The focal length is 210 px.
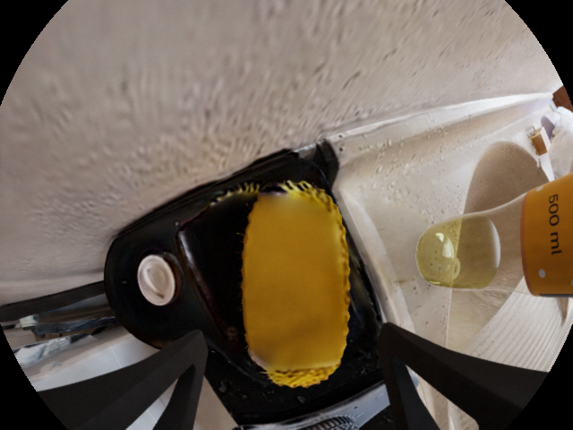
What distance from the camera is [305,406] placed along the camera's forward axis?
12.7 centimetres

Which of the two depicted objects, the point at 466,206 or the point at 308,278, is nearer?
the point at 308,278

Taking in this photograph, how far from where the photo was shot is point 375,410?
10.7 centimetres

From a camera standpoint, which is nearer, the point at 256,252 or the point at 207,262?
the point at 256,252

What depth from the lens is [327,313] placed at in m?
0.10

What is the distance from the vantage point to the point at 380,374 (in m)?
0.13

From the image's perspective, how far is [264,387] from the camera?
0.430 feet

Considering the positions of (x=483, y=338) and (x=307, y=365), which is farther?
(x=483, y=338)

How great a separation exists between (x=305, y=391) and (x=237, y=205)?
160 mm

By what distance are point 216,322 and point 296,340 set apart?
6.5 cm

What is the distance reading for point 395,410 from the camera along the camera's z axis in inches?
1.84

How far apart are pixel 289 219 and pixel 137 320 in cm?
14.7

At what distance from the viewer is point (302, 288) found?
0.10 m

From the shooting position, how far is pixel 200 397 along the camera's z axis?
13.36 inches

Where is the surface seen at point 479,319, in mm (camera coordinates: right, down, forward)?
(344, 186, 230)

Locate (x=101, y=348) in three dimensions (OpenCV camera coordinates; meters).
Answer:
(-0.289, 0.209, 0.190)

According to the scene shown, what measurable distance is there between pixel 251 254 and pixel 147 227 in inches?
3.13
